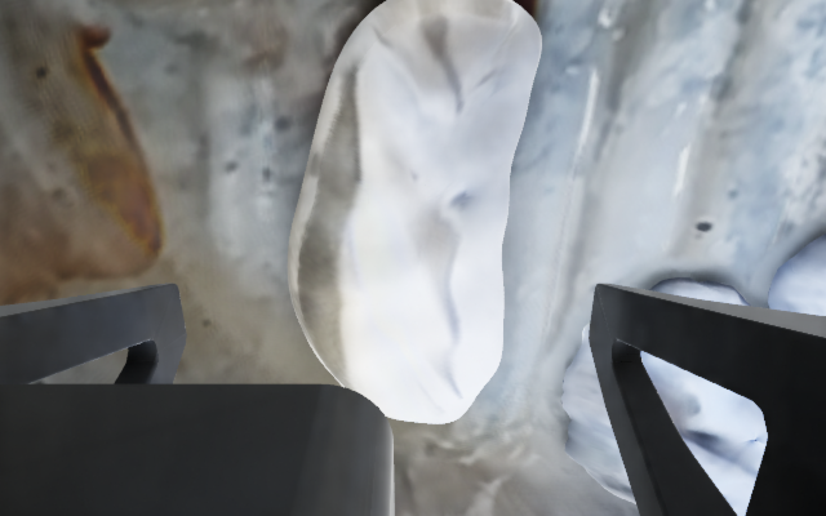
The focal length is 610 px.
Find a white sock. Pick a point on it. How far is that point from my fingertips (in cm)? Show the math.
Where the fingertips would meet: pixel (387, 311), depth: about 13.2 cm
White sock: pixel (411, 74), depth: about 13.6 cm
Ahead = object depth - fingertip depth = 13.6 - 13.2 = 0.4 cm
Right of the fingertips: about 0.5 cm
Down from the fingertips: about -5.3 cm
Distance = sqrt(ahead^2 + right^2 + down^2) = sqrt(0.4^2 + 0.5^2 + (-5.3)^2) = 5.3 cm
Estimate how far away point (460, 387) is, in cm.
17.2
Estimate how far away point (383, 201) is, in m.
0.146
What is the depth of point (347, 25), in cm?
15.2
